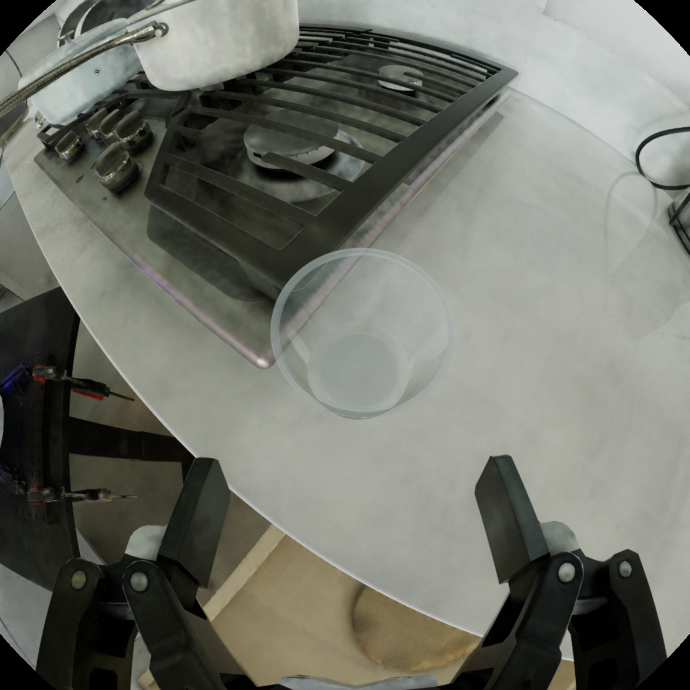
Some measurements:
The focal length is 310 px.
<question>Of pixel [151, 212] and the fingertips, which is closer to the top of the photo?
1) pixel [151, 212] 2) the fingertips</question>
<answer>1)</answer>
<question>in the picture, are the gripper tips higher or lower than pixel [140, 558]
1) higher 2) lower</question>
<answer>1)</answer>
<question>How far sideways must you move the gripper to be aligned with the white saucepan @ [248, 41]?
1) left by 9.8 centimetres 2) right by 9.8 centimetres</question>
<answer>1)</answer>
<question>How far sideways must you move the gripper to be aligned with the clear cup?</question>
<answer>right by 0.8 centimetres</answer>
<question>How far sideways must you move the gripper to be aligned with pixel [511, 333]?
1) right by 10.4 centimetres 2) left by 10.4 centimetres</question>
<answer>1)</answer>
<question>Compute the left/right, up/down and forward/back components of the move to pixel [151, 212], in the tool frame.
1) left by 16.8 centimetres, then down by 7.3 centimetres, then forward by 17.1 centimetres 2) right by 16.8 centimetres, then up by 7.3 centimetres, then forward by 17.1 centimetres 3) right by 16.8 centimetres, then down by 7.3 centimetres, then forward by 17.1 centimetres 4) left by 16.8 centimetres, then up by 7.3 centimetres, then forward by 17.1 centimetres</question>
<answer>4)</answer>
